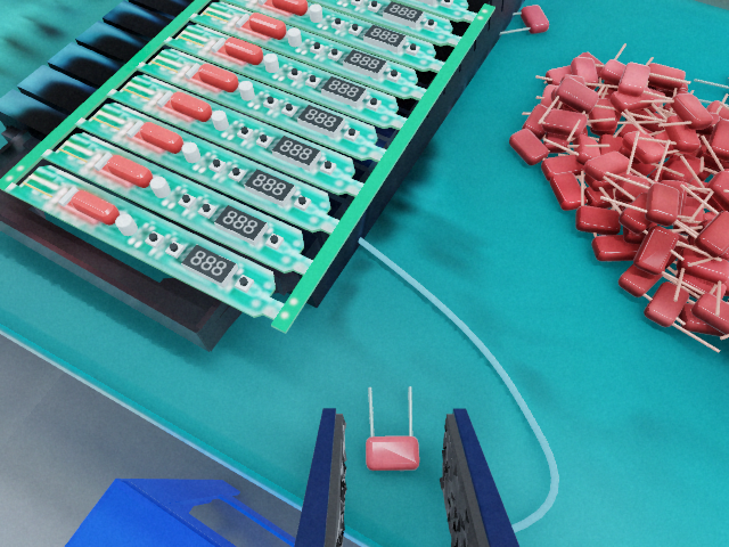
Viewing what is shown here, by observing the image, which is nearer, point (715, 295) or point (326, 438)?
point (326, 438)

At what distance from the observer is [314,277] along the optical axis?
6.51 inches

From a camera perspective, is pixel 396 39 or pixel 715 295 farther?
pixel 396 39

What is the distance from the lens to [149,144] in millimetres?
192

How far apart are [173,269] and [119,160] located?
0.04 meters

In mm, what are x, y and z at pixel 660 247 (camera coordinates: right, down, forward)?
(103, -9, 189)

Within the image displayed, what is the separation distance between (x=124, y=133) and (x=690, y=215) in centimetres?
21.3

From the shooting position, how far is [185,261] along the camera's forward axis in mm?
165

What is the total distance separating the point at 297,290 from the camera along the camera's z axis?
16.3 cm

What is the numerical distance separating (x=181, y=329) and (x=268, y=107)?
87 millimetres

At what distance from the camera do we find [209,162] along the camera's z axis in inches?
7.39

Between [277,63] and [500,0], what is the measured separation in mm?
113

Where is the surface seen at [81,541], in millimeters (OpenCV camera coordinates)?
(-226, 214, 432)

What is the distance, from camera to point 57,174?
18.5cm

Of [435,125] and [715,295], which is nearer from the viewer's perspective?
[715,295]

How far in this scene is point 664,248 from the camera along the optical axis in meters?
0.19

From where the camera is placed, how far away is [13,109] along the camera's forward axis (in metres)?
0.20
